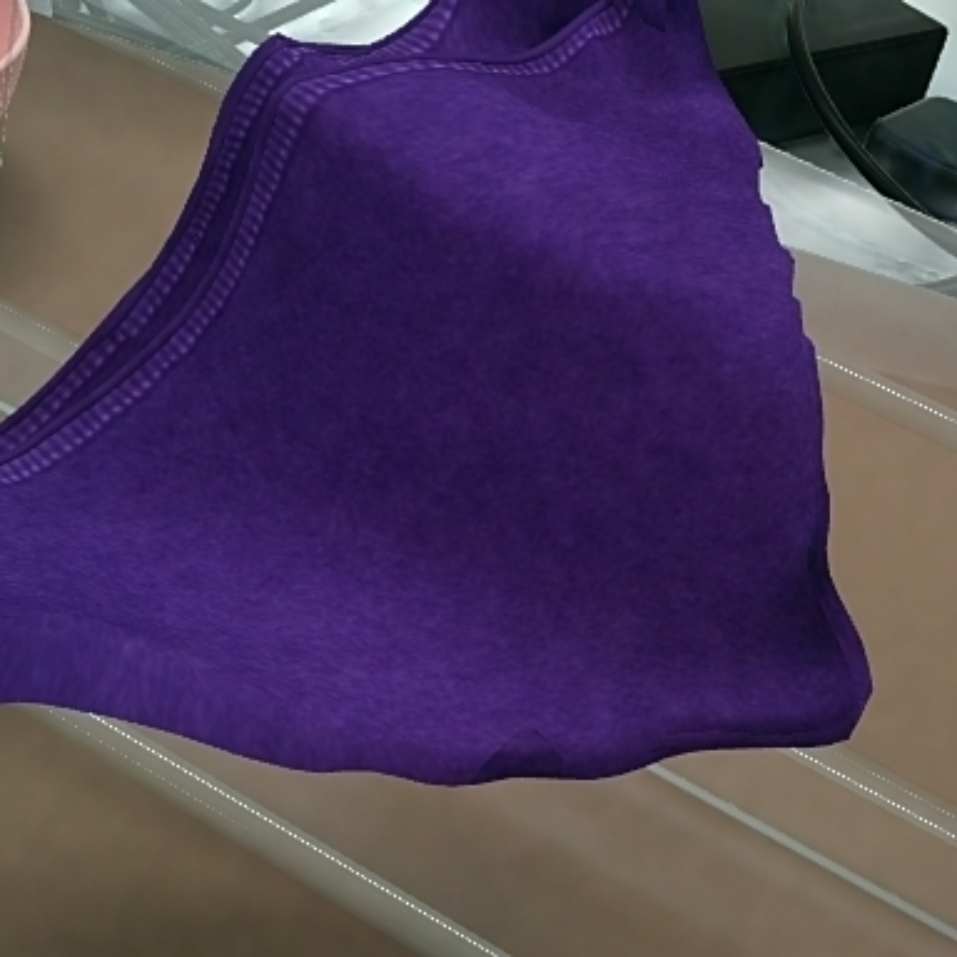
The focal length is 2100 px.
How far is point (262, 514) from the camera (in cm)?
34.0
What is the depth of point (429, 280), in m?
0.32
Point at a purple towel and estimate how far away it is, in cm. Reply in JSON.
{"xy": [527, 357], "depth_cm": 31.9}
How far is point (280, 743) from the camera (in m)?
0.30
